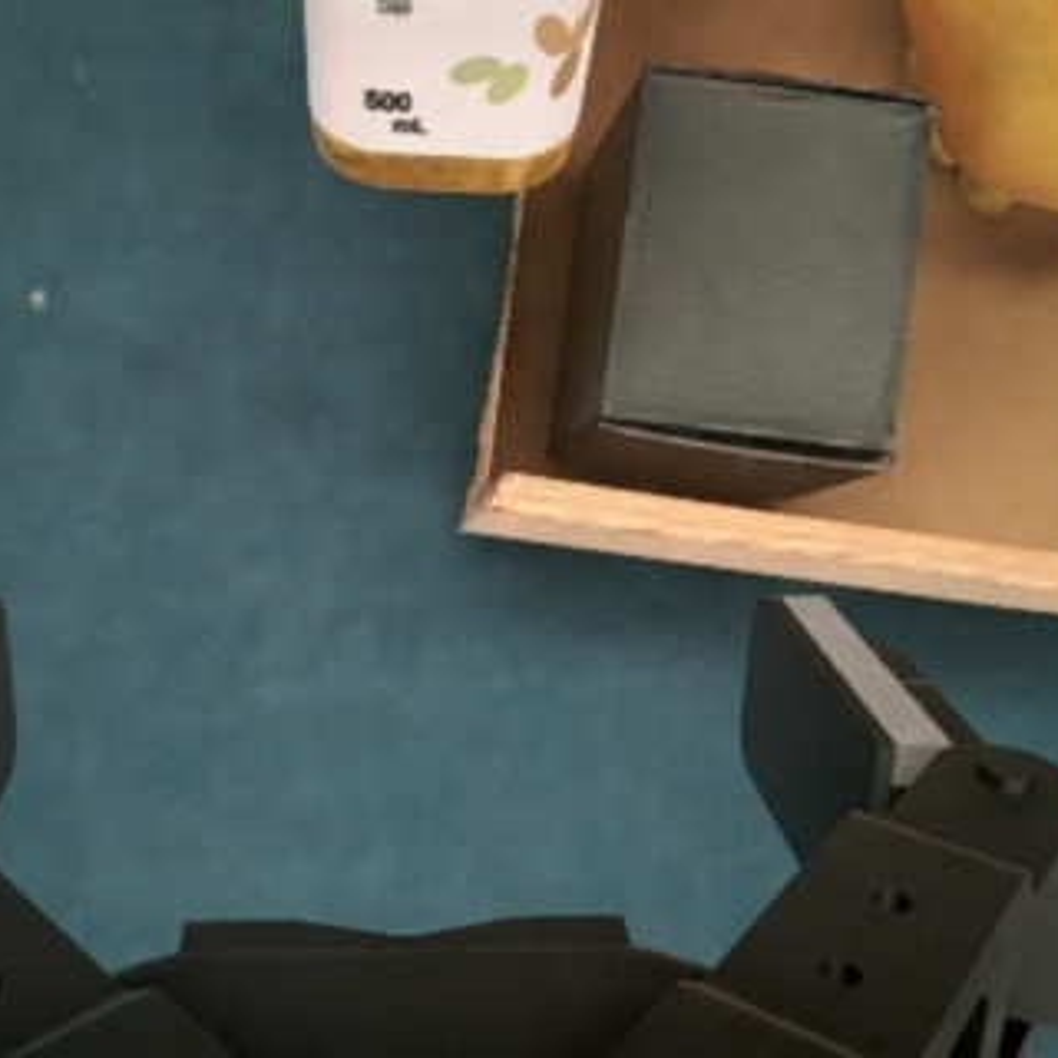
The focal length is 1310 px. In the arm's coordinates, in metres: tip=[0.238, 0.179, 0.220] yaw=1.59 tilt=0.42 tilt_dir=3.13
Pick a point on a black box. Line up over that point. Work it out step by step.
Black box: at (762, 391)
Spot straight below the gripper: (350, 632)
Gap right in the picture: about 0.115 m
Gap up in the picture: about 0.068 m
Picture right, in the arm's axes = (cos(yaw), sin(yaw)) = (cos(1.59), sin(1.59)) = (-0.019, 1.000)
Picture up, in the arm's axes = (-sin(yaw), cos(yaw)) = (-1.000, -0.019)
Move = gap right * picture right + gap up * picture up = 0.115 * (-0.019, 1.000) + 0.068 * (-1.000, -0.019) = (-0.070, 0.114) m
Goal = tip + move = (0.238, 0.179) + (-0.070, 0.114) = (0.168, 0.293) m
Length of the move = sqrt((-0.070)^2 + 0.114^2) = 0.134 m
Already lined up (within 0.02 m)? 0.134 >= 0.02, so no
